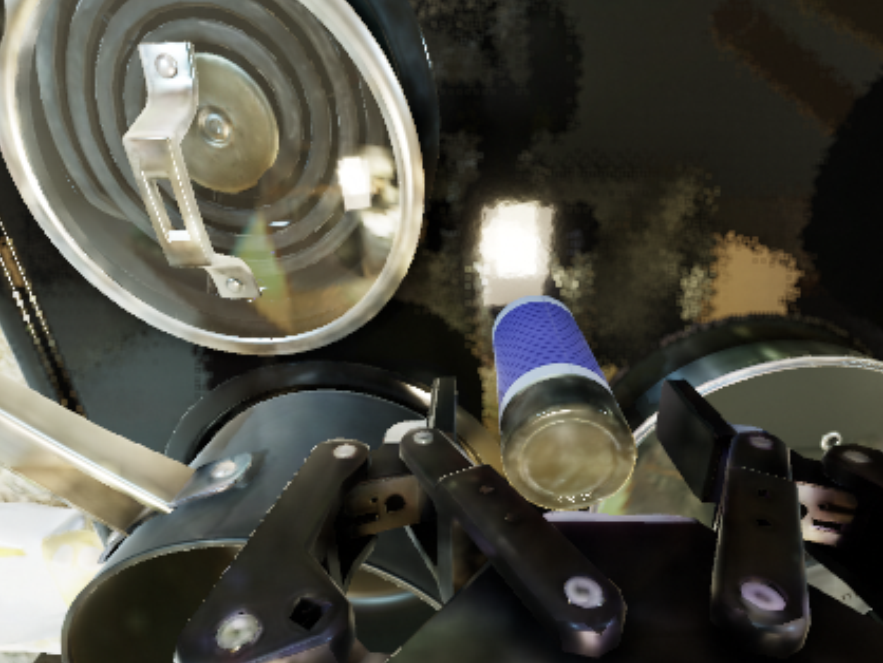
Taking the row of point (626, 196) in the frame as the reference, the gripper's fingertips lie below it.
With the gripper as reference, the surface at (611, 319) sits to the right.
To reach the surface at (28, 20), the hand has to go left.
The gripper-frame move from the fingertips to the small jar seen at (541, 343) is 0.001 m to the left, 0.010 m up and 0.028 m forward.
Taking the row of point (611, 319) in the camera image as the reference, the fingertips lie below it.
